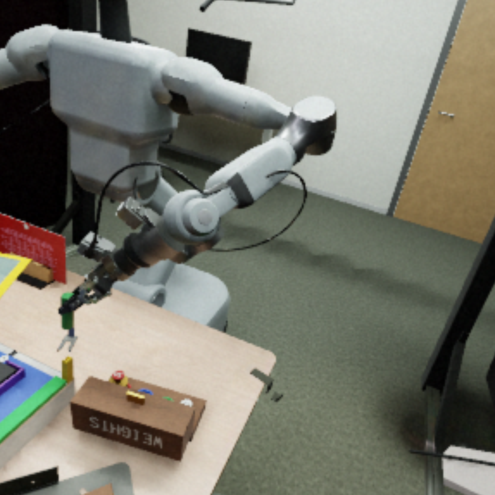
1. The case length? (Unit: centimeters) Digits only.
20.9
2. What's the distance between the red panel seen at (x=21, y=233) and the blue panel seen at (x=0, y=411)? (Unit: centimeters) Digits only.
50.3
